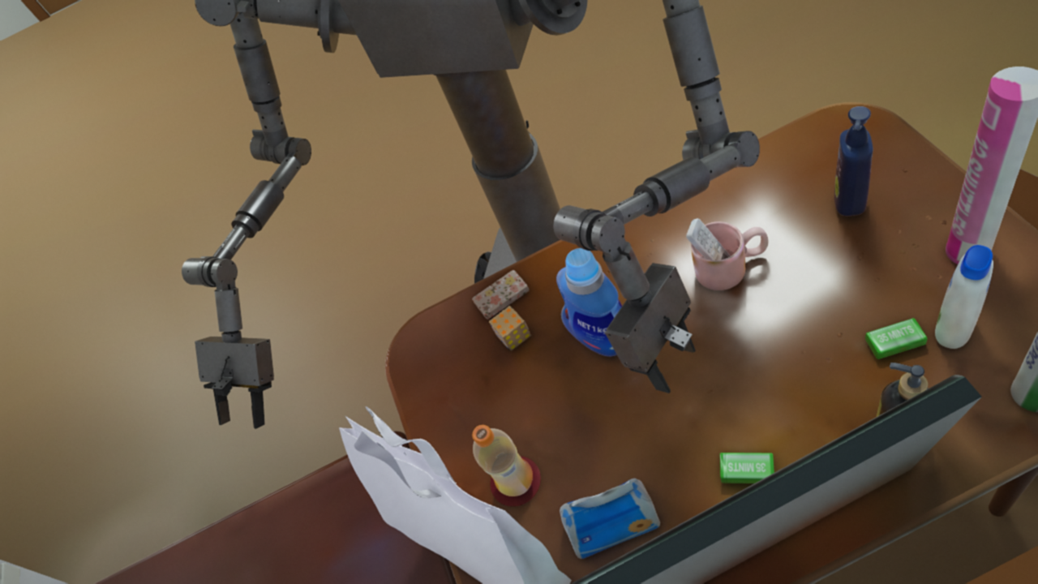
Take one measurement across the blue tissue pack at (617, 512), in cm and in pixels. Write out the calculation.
True span ≈ 14.5 cm
Opposite edges: (567, 533), (651, 499)
Span in pixels = √((651 − 567)² + (533 − 499)²) = 91 px
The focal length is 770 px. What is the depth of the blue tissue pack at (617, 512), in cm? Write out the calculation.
Distance from the camera = focal length × true span / span in pixels = 770 × 14.5 / 91 = 122.7 cm
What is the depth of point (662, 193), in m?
1.157
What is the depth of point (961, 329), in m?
1.259
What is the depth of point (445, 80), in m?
1.514
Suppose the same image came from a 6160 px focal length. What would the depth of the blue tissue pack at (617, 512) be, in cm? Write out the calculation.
Distance from the camera = focal length × true span / span in pixels = 6160 × 14.5 / 91 = 981.5 cm
